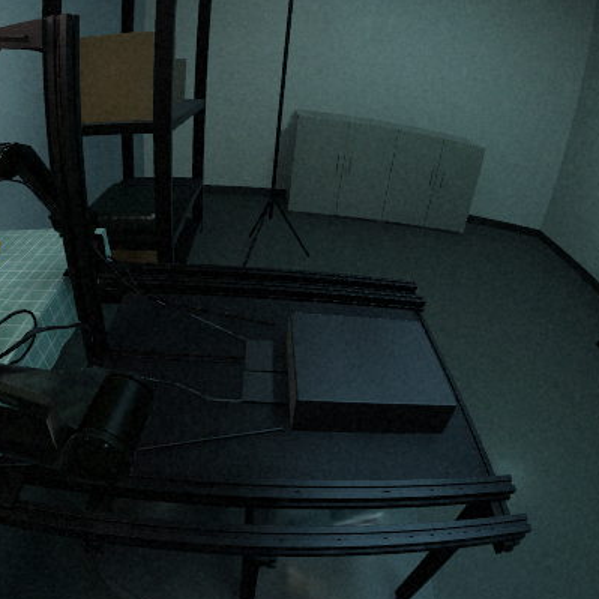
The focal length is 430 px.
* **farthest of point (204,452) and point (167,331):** point (167,331)
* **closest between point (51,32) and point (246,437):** point (51,32)
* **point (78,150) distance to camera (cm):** 55
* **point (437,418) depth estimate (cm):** 64
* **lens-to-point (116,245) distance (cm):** 191
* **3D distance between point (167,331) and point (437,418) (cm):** 53
